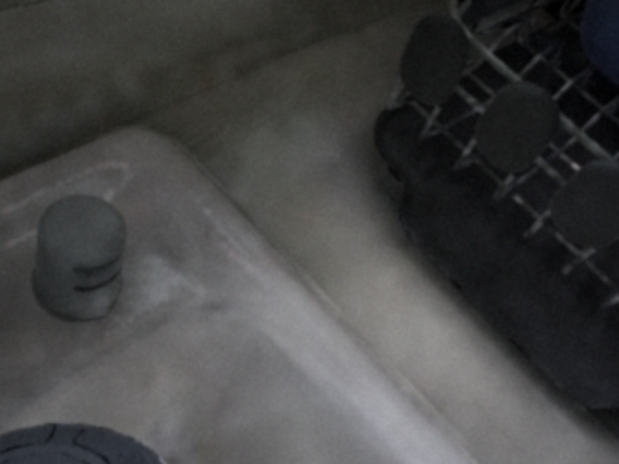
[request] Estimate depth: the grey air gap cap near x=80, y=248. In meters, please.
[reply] 0.288 m.
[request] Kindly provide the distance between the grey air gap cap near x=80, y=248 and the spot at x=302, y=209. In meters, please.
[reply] Just about 0.178 m.
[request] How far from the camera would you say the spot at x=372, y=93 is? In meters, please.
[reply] It's roughly 0.536 m from the lens.
